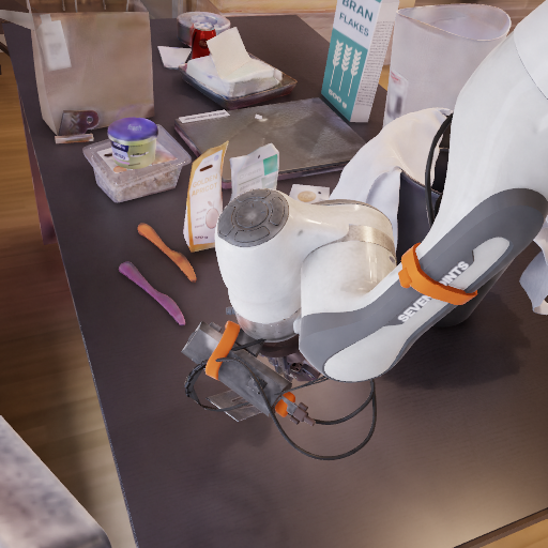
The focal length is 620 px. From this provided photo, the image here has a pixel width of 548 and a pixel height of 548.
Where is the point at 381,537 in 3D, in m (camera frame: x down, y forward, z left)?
(0.312, 0.733, -0.127)

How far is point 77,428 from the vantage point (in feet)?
5.476

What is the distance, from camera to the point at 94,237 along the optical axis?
43.26 inches

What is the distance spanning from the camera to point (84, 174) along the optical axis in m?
1.244

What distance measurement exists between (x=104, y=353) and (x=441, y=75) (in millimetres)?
815

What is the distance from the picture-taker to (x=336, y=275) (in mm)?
568

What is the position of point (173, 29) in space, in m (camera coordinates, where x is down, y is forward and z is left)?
(-0.750, 1.903, 0.307)

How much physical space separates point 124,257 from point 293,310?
497 mm

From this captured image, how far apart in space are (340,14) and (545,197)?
3.947ft

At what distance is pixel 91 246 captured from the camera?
1.078 meters

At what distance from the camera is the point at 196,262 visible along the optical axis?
1.076m

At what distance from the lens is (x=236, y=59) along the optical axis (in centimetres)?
156.1

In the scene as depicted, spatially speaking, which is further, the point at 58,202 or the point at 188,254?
the point at 58,202

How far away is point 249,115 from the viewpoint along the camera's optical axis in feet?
4.823

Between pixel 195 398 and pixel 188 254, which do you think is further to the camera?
pixel 188 254

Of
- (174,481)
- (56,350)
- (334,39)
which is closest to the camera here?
(174,481)

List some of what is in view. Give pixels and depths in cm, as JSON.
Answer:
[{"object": "tub", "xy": [141, 127], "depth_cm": 116.1}, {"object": "food box", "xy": [349, 33], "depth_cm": 148.7}, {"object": "snack pouch", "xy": [207, 174], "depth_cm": 99.4}, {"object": "dark tray", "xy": [283, 78], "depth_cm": 165.2}]

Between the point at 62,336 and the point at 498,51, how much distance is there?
1.711 metres
